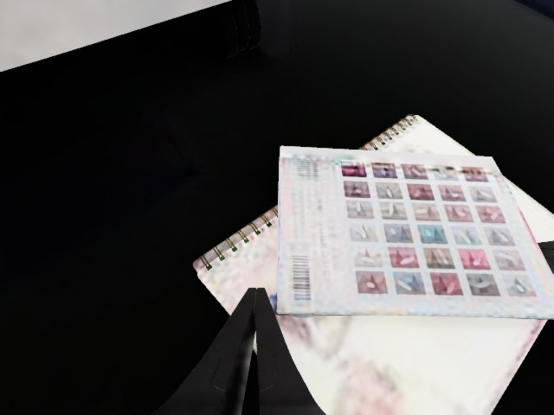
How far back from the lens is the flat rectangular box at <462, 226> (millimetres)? Roughly 132 mm
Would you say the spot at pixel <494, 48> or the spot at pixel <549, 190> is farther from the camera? The spot at pixel <494, 48>
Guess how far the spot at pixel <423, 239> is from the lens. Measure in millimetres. Roughly 127 mm
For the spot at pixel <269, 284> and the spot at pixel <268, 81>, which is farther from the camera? The spot at pixel <268, 81>
